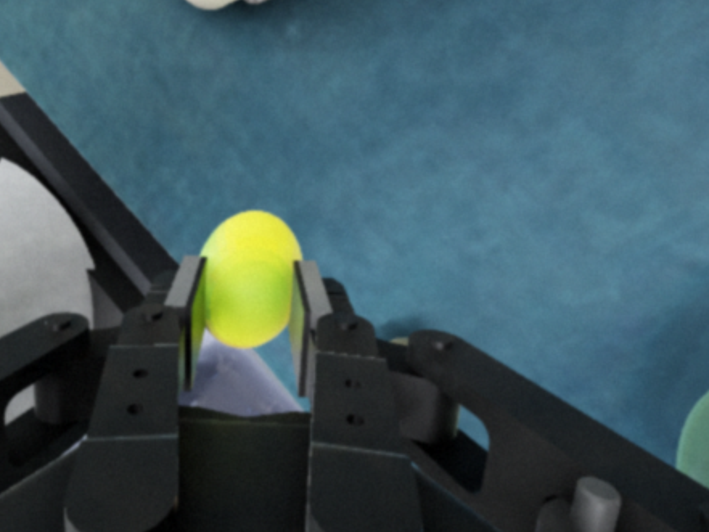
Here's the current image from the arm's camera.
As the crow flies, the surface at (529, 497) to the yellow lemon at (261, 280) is 7.9cm.
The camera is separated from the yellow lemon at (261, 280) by 14.7cm.
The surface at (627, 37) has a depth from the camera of 18.9cm.
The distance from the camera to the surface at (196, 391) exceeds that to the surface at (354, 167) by 21.1cm.
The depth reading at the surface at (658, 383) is 24.2cm.
